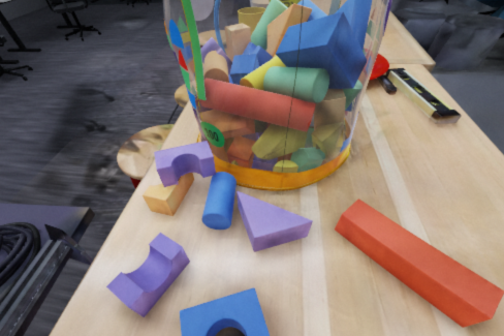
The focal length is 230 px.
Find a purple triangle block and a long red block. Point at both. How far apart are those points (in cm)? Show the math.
Purple triangle block: at (286, 228), depth: about 26.9 cm
Long red block: at (391, 248), depth: about 24.7 cm
Gap in the image plane: about 11.0 cm
Depth gap = 26.9 - 24.7 = 2.2 cm
Distance = sqrt(gap in the image plane^2 + depth gap^2) = sqrt(11.0^2 + 2.2^2) = 11.2 cm
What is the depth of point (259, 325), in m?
0.206
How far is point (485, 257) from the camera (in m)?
0.273
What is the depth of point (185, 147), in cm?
32.3
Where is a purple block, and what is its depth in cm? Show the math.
Location: (179, 163)
Edge pixels: (157, 169), (213, 158)
Size in the image = sqrt((213 - 157)^2 + (169 - 158)^2) = 57 px
True size: about 7.5 cm
Depth = focal length * true size / size in the image = 230 * 7.5 / 57 = 30.3 cm
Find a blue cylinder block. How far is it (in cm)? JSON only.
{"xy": [218, 216], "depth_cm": 29.1}
